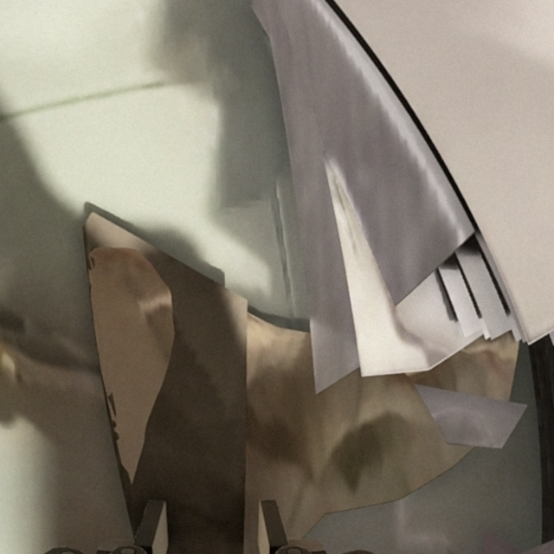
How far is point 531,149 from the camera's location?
8.5 centimetres

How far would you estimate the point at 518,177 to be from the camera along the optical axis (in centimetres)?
8.4

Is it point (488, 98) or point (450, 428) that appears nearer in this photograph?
point (488, 98)

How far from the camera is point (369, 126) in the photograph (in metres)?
0.120

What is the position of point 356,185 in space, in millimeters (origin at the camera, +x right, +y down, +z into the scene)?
(24, -27, 129)

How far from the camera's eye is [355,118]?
0.124m

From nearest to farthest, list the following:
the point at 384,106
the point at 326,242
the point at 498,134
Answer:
the point at 498,134
the point at 384,106
the point at 326,242

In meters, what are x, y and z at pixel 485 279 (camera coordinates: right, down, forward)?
(0.055, 0.000, 0.109)

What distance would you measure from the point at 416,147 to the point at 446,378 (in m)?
0.113

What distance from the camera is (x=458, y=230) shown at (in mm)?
100

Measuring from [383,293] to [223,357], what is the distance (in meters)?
0.068

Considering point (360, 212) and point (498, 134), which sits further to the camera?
point (360, 212)

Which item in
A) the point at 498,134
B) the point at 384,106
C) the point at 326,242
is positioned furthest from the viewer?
the point at 326,242

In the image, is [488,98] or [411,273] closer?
[488,98]

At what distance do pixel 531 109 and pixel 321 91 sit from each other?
0.069 m

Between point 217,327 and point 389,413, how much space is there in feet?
0.261

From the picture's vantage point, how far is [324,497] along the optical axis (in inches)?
6.78

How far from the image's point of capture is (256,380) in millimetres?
170

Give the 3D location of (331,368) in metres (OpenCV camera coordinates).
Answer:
(0.020, 0.034, 0.164)

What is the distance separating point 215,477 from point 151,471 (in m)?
0.026

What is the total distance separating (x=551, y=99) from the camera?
3.44 inches

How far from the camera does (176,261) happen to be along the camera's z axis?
16.9cm

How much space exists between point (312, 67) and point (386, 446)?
0.488 feet
